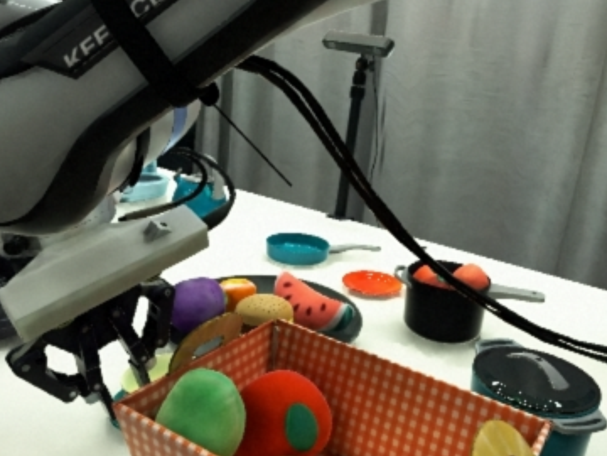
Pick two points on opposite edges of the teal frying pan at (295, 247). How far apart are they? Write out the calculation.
Physical size ≈ 21.0 cm
Opposite edges: (266, 249), (380, 249)
Size in the image = 380 − 266 = 114 px
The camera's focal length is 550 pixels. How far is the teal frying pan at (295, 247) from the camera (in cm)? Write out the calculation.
Depth = focal length × physical size ÷ size in the image = 550 × 21.0 ÷ 114 = 101.3 cm
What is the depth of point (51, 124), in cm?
24.5
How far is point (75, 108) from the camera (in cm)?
24.4
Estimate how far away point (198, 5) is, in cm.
22.6
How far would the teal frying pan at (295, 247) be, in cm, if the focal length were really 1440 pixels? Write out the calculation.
Depth = focal length × physical size ÷ size in the image = 1440 × 21.0 ÷ 114 = 265.3 cm
